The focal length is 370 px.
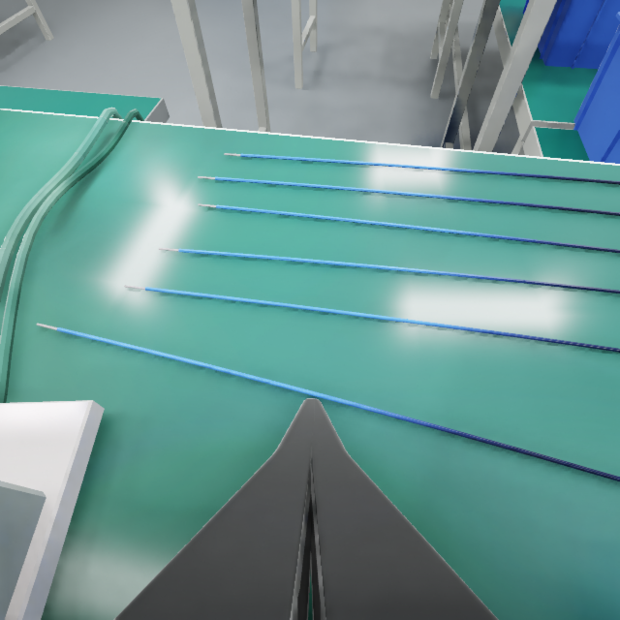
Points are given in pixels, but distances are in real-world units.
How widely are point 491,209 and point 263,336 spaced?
5.17 inches

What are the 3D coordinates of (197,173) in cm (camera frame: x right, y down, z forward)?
(-6.3, -7.6, 20.7)

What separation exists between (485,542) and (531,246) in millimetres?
127

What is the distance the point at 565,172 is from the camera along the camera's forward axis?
202 millimetres

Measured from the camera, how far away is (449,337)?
0.146 m

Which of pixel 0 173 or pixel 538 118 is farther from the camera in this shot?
pixel 538 118

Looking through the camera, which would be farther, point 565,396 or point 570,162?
point 570,162

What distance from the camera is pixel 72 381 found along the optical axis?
138 millimetres

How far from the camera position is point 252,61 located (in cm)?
123.5

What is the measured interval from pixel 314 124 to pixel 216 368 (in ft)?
6.029

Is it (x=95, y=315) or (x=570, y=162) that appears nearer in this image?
(x=95, y=315)

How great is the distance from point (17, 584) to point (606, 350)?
0.199 metres

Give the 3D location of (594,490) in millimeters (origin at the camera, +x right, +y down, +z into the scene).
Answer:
(88, 56, 115)

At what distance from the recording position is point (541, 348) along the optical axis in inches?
5.61

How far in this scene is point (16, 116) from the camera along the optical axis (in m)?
0.244

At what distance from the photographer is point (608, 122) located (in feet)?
2.026

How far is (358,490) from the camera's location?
0.208ft

